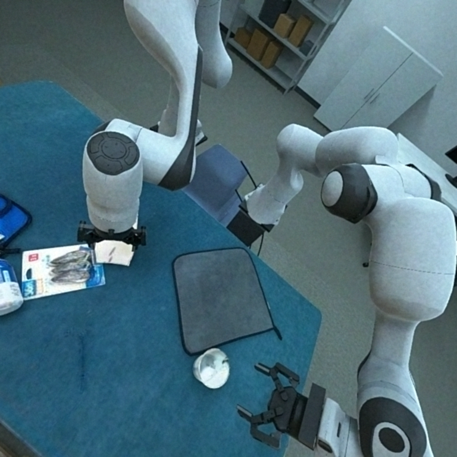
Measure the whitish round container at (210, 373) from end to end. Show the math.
Physical size ≈ 8.3 cm
Edge pixels: (200, 355), (226, 381)
Size in pixels = √((226 - 200)² + (381 - 355)²) = 37 px
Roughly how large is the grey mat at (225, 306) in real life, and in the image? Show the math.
Physical size ≈ 29.9 cm
Edge pixels: (215, 248), (232, 342)
Size in pixels = √((232 - 215)² + (342 - 248)²) = 96 px
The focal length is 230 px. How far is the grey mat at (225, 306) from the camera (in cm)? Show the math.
Distance from the camera = focal length × physical size / size in pixels = 230 × 29.9 / 96 = 71.6 cm
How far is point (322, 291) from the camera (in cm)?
184.4
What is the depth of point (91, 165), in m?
0.313
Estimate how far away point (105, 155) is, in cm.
32.2
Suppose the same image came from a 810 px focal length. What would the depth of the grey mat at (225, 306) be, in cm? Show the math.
Distance from the camera = focal length × physical size / size in pixels = 810 × 29.9 / 96 = 252.3 cm
